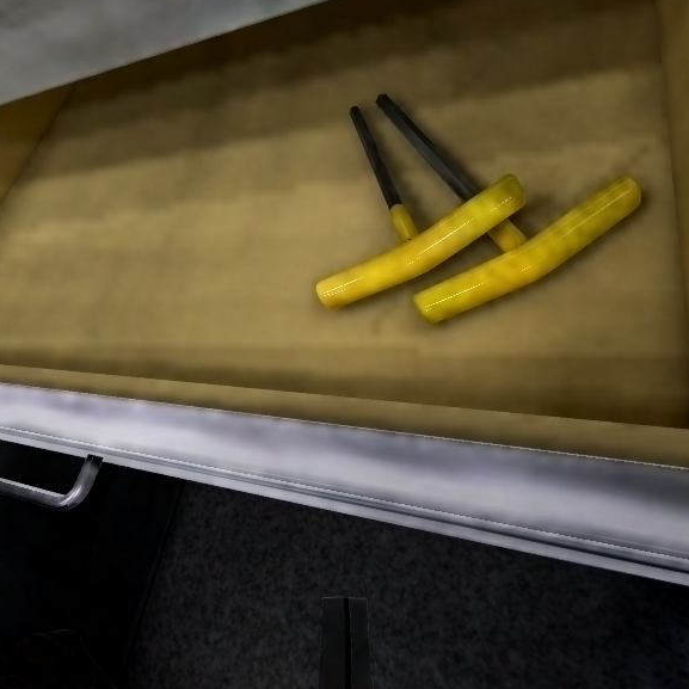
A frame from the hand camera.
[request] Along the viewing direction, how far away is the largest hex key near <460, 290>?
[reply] Approximately 23.7 cm.
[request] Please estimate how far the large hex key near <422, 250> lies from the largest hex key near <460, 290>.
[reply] It comes to 3.2 cm.
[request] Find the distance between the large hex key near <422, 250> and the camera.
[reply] Close to 24.6 cm.
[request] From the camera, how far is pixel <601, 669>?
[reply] Maybe 58.3 cm.
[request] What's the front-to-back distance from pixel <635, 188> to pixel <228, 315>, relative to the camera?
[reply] Around 8.8 cm, I think.
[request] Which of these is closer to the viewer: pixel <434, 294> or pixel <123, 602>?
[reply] Closer: pixel <434, 294>
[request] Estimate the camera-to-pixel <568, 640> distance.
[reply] 60.8 cm.
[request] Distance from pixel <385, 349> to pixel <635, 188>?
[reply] Approximately 15.4 cm.
